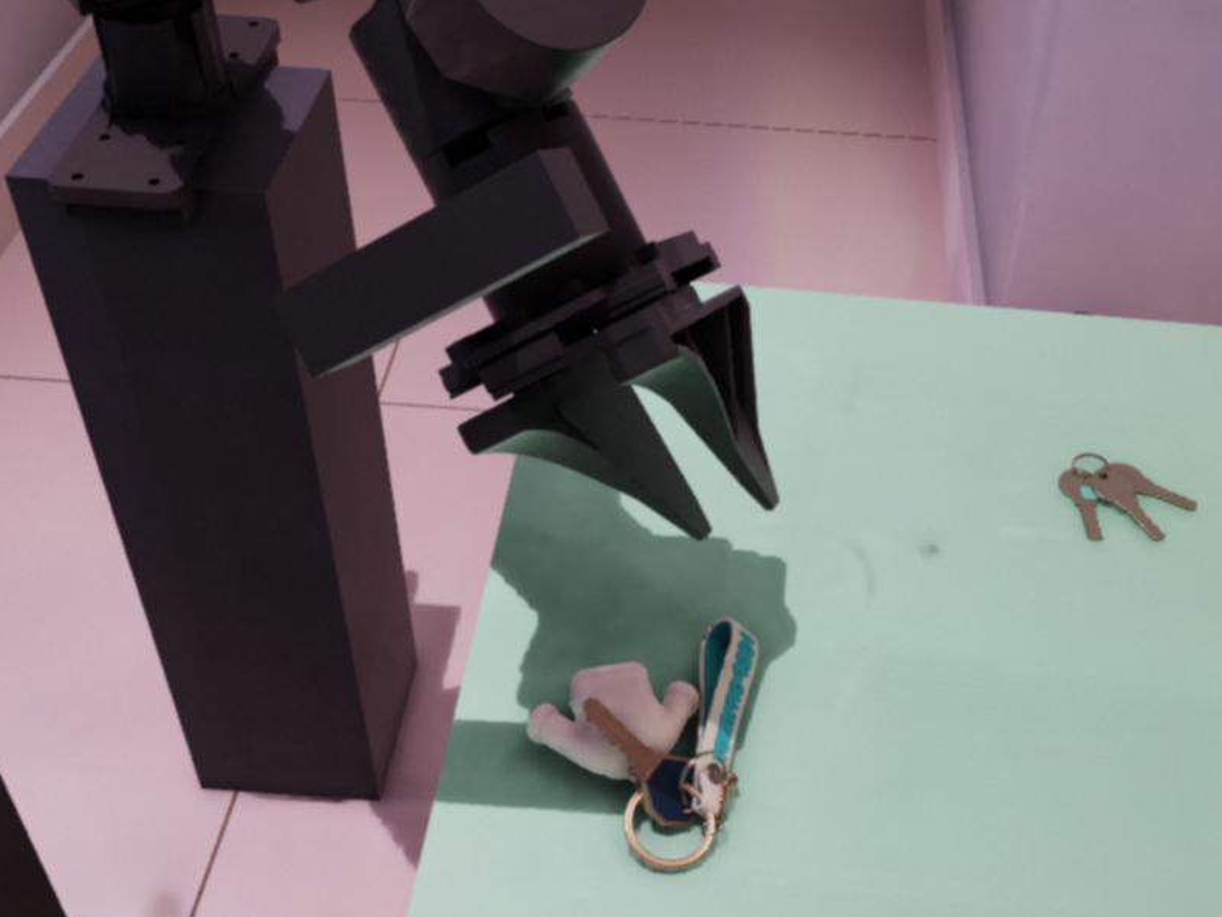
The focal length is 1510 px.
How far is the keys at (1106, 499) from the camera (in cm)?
65.5
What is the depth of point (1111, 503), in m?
0.656
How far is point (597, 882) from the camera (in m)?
0.505
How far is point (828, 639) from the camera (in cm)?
59.1
